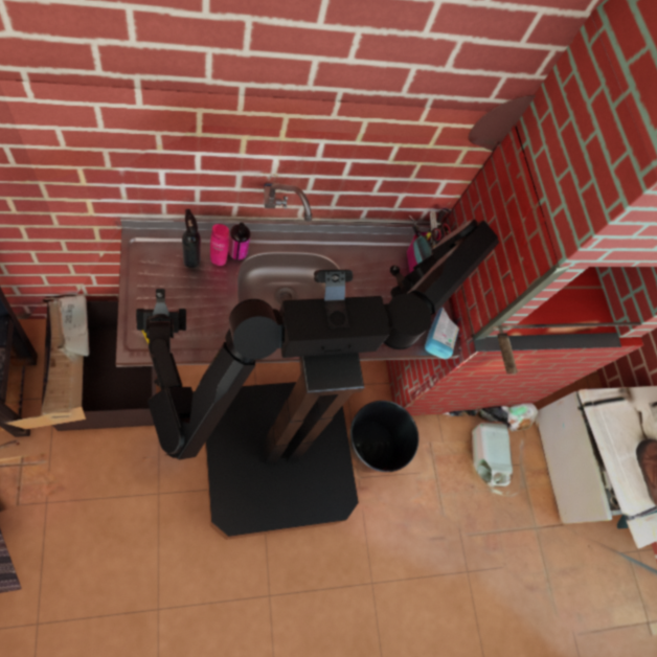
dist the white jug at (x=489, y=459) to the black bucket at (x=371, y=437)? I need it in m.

Approximately 0.55 m

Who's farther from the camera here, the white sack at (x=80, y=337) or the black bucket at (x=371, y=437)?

The black bucket

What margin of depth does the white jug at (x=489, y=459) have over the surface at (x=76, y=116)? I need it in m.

Approximately 1.19 m

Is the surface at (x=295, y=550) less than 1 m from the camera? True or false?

False

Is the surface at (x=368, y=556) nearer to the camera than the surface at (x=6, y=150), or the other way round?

The surface at (x=6, y=150)

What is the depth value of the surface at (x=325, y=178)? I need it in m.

Approximately 1.94 m

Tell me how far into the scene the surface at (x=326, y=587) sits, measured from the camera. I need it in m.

Approximately 2.50 m

